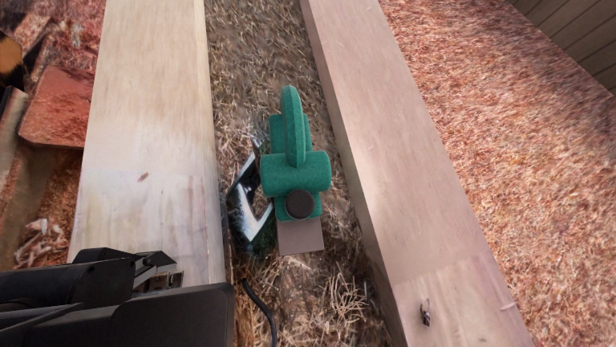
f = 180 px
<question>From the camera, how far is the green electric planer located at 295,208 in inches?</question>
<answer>~10.2in</answer>
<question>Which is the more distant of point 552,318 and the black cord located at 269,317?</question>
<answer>Point 552,318</answer>
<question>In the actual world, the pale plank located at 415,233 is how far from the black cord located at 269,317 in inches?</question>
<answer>~10.2in</answer>
